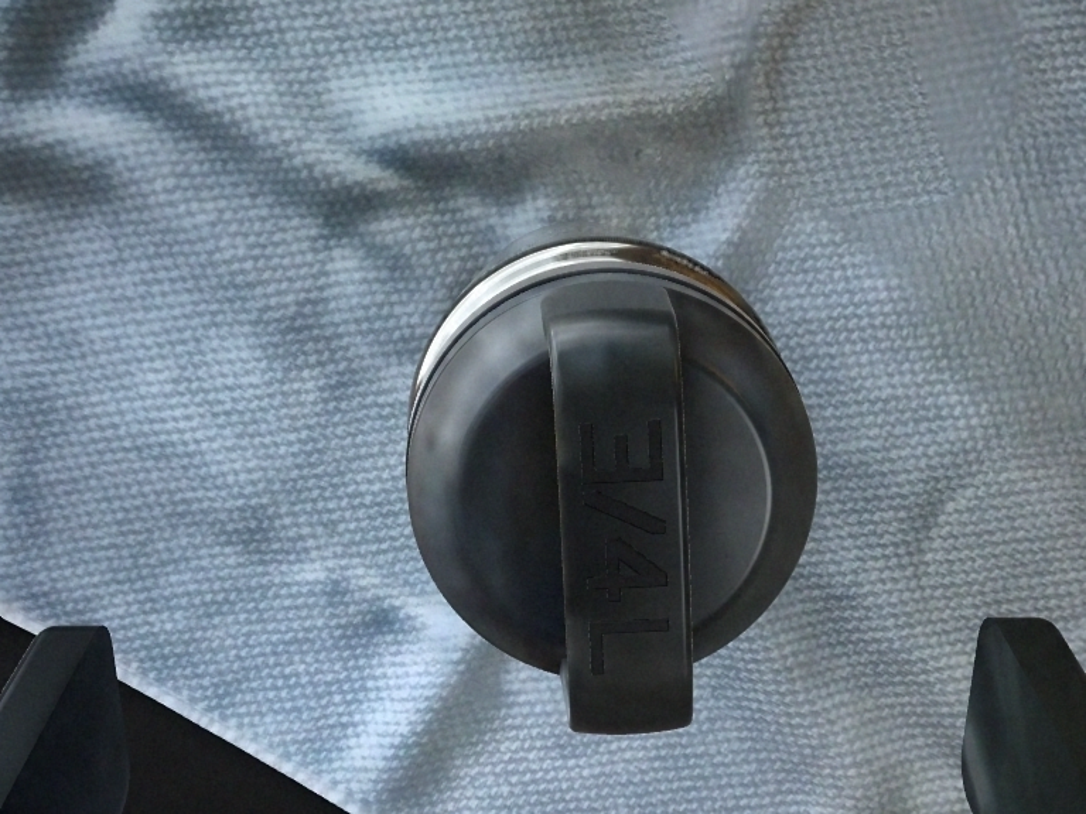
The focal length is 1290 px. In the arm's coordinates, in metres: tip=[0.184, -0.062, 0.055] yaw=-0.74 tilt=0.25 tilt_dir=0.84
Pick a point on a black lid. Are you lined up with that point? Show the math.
Black lid: at (624, 389)
Where the gripper would land: (546, 475)
Error right in the image ≈ 0.011 m
Error up in the image ≈ 0.019 m
Image right, in the arm's axes = (cos(yaw), sin(yaw)) = (cos(-0.74), sin(-0.74)) = (0.738, -0.674)
Image up, in the arm's axes = (-sin(yaw), cos(yaw)) = (0.674, 0.738)
Move = error right × image right + error up × image up = 0.011 × (0.738, -0.674) + 0.019 × (0.674, 0.738) = (0.021, 0.007) m
Target = tip + move = (0.184, -0.062) + (0.021, 0.007) = (0.205, -0.055) m
Distance to move = √(0.021² + 0.007²) = 0.022 m
Lined up (within 0.02 m)? 0.022 ≥ 0.02, so no
